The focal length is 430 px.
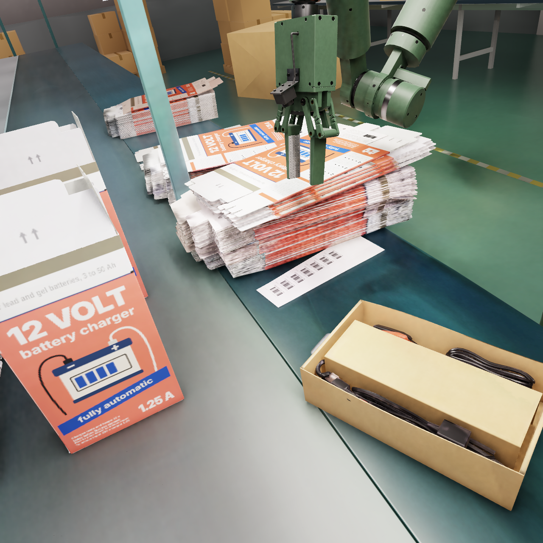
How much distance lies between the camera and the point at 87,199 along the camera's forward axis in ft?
1.494

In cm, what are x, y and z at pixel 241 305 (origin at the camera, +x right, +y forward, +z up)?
(-5.4, 78.9, -6.2)

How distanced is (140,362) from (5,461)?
236 millimetres

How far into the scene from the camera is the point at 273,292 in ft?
2.623

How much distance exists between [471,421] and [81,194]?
1.571 feet

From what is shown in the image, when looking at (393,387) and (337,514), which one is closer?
(337,514)

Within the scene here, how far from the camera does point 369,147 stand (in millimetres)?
879

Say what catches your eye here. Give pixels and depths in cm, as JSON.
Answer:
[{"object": "flat carton", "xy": [366, 166], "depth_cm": 81.6}, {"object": "stacked cartons", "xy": [173, 94], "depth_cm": 184.4}, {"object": "white label sheet", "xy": [317, 271], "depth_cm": 83.3}]

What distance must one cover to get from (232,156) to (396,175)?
0.476m

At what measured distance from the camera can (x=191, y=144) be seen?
122.6 centimetres

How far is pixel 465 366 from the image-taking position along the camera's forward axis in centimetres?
52.9

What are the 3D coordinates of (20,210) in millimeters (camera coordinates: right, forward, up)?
(-251, 434, 61)

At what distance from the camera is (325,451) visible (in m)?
0.533

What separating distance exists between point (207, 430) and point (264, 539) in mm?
161

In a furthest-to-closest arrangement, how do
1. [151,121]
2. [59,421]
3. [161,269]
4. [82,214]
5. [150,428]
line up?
[151,121]
[161,269]
[150,428]
[59,421]
[82,214]

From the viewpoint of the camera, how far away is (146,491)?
524 mm

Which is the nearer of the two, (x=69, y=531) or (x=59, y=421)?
(x=69, y=531)

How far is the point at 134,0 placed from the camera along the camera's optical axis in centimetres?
81.5
